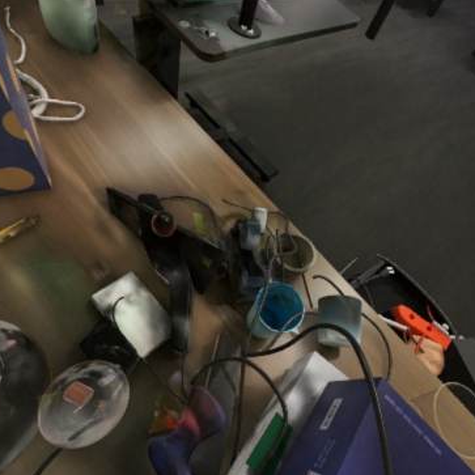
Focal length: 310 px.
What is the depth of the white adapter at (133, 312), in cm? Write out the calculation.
Actual span ≈ 12.2 cm
Edges: (110, 284), (160, 345)
Span in the image = √((160 − 110)² + (345 − 284)²) = 79 px
Depth = focal length × actual span / span in the image = 310 × 12.2 / 79 = 47.9 cm
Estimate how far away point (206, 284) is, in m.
0.520
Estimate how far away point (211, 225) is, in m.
0.600
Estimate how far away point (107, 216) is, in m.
0.544
